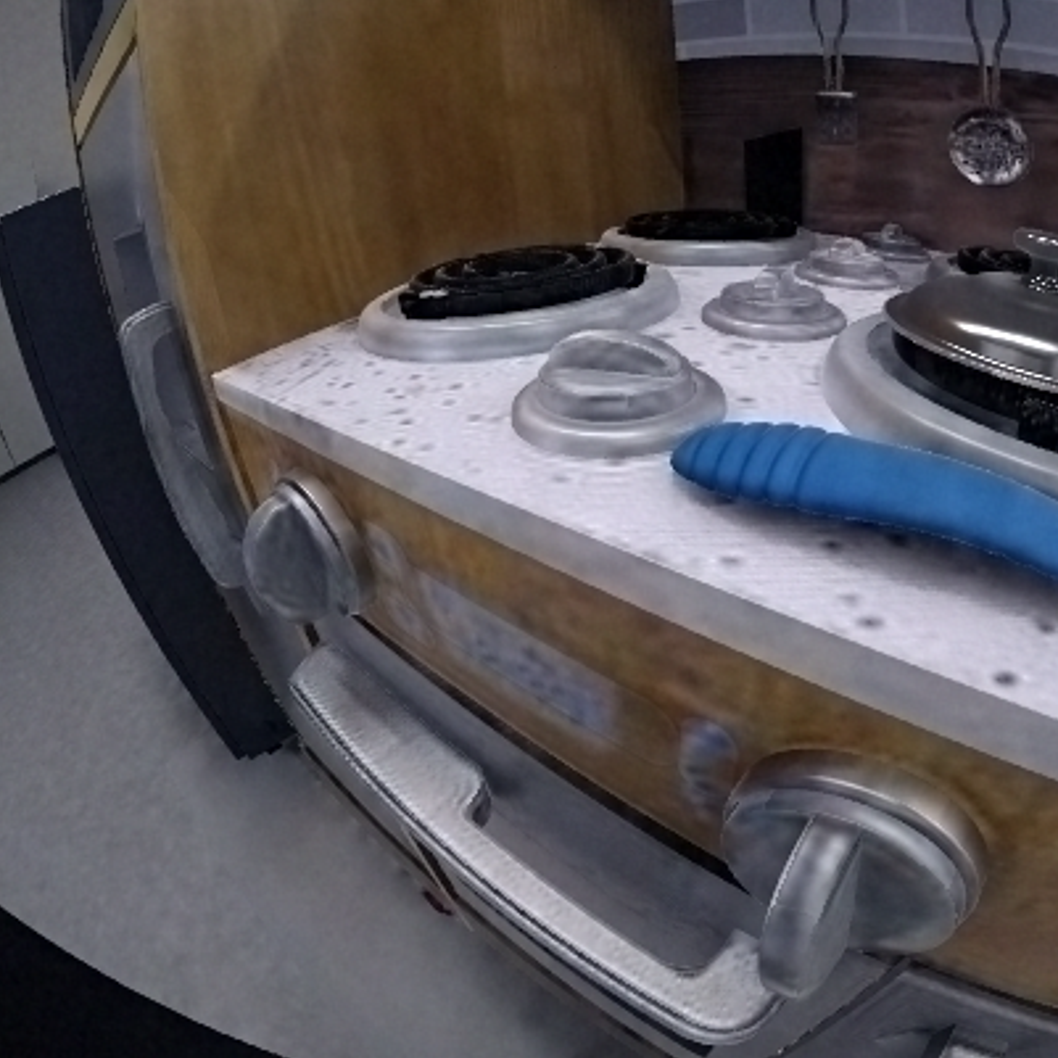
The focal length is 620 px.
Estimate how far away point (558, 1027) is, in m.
0.456
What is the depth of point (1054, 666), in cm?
7.0
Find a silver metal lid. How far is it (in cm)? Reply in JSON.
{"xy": [966, 310], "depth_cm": 12.1}
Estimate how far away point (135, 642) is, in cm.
96.8
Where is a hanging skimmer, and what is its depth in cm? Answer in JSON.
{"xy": [1017, 156], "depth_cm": 24.7}
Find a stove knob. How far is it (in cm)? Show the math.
Position in the image: (623, 373)
Endpoints: (538, 375), (693, 375)
Size in the image = 693 − 538 = 155 px
Real size ≈ 3.7 cm
Depth = focal length × real size / size in the image = 620 × 3.7 / 155 = 14.8 cm
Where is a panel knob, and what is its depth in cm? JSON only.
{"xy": [280, 558], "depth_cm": 18.9}
